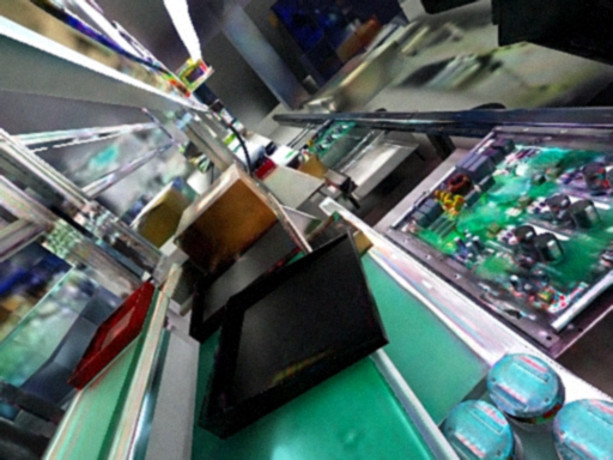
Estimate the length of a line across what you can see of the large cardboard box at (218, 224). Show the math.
True size ≈ 20.3 cm
Opposite edges: (187, 255), (258, 187)
Size in pixels = √((258 - 187)² + (255 - 187)²) = 98 px
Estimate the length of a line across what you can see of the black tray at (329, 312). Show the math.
True size ≈ 19.2 cm
Opposite edges: (208, 379), (369, 284)
Size in pixels = √((369 - 208)² + (379 - 284)²) = 187 px
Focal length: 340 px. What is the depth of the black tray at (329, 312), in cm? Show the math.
Distance = focal length × true size / size in pixels = 340 × 19.2 / 187 = 34.9 cm
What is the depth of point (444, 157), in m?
1.05
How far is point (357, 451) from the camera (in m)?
0.22
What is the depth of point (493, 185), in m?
0.59
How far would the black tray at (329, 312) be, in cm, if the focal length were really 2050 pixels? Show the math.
Distance = focal length × true size / size in pixels = 2050 × 19.2 / 187 = 210.5 cm
